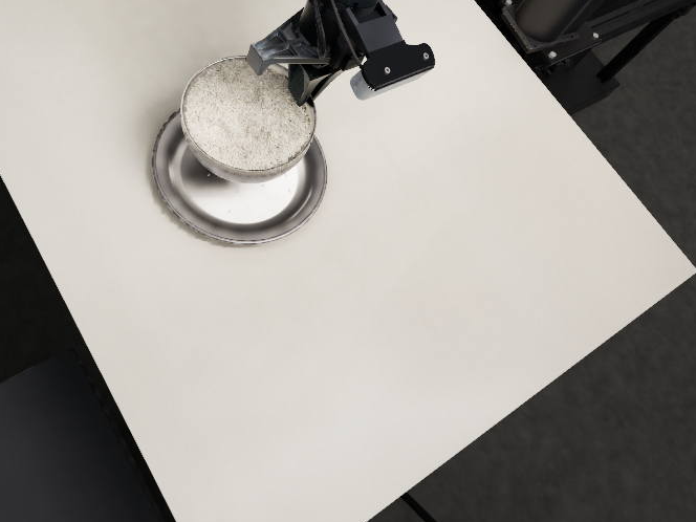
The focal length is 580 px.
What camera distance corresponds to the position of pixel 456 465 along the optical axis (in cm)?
138.6

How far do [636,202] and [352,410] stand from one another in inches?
19.31

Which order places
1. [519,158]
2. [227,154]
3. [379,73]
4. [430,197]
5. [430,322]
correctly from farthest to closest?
[519,158]
[430,197]
[430,322]
[227,154]
[379,73]

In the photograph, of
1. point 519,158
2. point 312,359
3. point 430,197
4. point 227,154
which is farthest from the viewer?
point 519,158

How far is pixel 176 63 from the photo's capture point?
2.260 feet

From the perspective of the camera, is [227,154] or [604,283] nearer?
[227,154]

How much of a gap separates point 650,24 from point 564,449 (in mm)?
1056

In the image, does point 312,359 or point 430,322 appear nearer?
point 312,359

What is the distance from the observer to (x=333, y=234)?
0.663m

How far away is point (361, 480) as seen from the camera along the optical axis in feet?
1.864

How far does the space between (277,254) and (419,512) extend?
0.831m

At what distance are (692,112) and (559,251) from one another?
169.9 centimetres

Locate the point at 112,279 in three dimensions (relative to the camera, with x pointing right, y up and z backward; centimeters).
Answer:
(-24.0, -1.9, -56.8)

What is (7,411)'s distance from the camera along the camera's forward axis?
26.59 inches

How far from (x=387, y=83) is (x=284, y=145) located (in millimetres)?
137

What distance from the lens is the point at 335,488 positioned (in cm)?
55.8

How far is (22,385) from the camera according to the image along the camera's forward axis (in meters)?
0.691

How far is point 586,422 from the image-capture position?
1530 mm

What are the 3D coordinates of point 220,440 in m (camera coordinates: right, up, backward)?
(-0.122, -0.171, -0.542)

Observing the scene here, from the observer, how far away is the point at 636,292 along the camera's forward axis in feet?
2.475

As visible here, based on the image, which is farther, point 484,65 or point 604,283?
point 484,65

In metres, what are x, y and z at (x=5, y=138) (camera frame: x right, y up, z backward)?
(-0.370, 0.132, -0.589)

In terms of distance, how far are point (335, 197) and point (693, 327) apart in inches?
57.67
